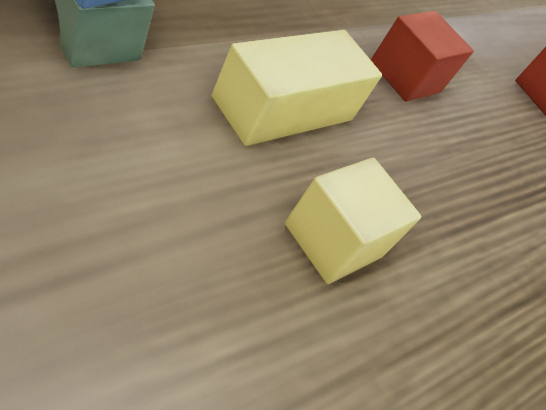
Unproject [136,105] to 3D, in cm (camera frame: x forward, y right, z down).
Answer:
(22.4, -5.2, -3.8)

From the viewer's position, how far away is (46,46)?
0.737 ft

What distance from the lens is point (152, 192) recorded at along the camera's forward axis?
0.666 feet

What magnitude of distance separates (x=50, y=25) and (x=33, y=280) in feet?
0.37

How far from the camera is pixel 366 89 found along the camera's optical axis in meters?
0.25

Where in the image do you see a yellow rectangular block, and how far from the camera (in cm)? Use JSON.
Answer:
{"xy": [265, 99], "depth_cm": 21.3}

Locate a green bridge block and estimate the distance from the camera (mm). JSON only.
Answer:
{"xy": [128, 25], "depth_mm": 220}

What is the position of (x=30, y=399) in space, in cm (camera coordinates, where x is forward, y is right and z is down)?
(15.1, -6.2, 5.0)

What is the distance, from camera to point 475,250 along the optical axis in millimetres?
246

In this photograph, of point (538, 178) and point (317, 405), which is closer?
point (317, 405)

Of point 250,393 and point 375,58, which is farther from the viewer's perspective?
point 375,58

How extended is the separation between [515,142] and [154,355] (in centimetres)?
21.9

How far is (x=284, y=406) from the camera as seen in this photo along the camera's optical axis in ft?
0.58

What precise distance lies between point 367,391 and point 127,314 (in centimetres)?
7.9

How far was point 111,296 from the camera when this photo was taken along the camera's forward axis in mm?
175

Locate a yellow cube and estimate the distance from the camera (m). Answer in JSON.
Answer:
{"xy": [363, 227], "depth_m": 0.190}

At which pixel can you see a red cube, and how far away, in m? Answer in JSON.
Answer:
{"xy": [413, 67], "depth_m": 0.280}

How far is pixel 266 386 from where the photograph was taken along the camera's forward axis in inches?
6.97

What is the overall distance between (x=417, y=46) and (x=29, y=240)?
19.0 cm

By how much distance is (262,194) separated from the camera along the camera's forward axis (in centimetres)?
22.1

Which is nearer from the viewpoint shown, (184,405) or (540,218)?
(184,405)
